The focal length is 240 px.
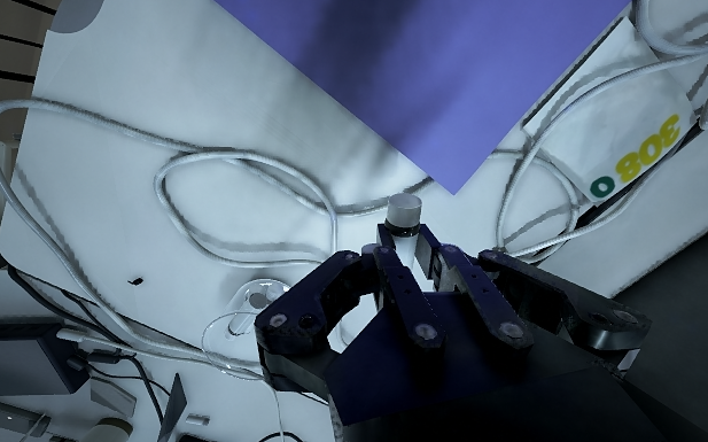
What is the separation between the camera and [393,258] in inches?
4.52

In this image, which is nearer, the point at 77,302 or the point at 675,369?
the point at 675,369

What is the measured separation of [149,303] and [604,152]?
62.3cm

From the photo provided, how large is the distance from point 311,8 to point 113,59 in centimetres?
20.2

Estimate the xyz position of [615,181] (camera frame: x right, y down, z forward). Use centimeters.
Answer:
(30.9, -4.6, 27.8)

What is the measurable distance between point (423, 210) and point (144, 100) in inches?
13.12

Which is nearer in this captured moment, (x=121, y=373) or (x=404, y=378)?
(x=404, y=378)

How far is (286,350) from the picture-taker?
0.248ft

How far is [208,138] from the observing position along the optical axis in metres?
0.269

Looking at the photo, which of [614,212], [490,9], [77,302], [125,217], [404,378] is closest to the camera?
[404,378]

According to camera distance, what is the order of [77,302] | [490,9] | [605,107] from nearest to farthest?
[490,9] < [605,107] < [77,302]

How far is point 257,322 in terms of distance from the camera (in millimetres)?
78

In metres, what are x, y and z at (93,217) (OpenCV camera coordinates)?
(-0.324, -0.004, 0.305)

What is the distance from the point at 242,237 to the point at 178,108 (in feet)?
0.520

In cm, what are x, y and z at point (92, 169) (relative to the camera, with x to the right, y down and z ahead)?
(-30.1, -5.9, 28.2)

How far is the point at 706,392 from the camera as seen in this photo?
265 mm

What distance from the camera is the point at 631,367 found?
319 millimetres

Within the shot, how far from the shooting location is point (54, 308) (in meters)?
0.353

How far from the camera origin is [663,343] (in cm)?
30.8

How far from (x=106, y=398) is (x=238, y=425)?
0.767ft

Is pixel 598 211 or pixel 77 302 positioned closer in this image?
pixel 598 211

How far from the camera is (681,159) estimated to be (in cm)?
28.2

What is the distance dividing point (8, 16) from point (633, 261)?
1.747 m
